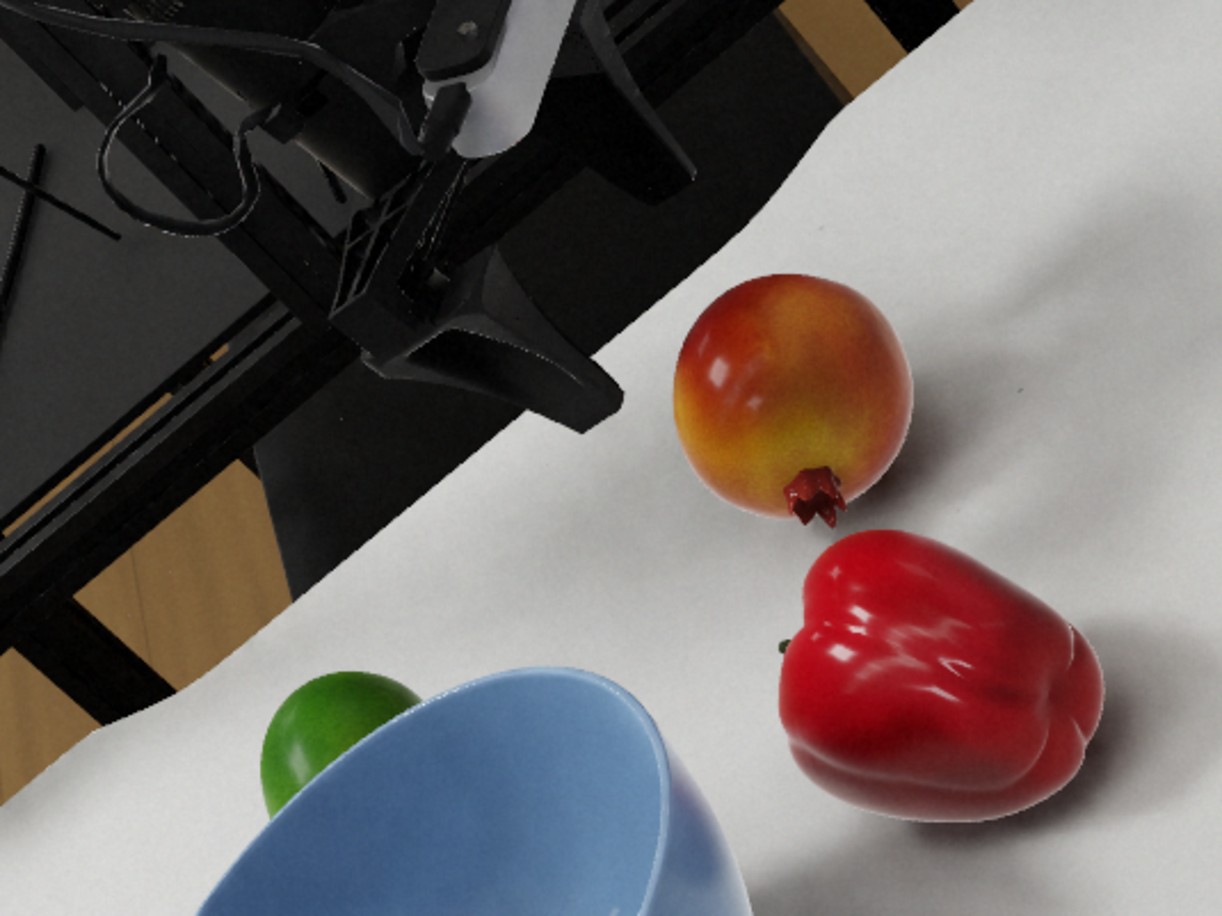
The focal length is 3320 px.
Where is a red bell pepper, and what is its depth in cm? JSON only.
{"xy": [1003, 693], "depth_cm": 89.3}
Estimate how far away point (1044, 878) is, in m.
0.91
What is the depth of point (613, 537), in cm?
117.2
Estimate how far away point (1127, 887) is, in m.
0.88
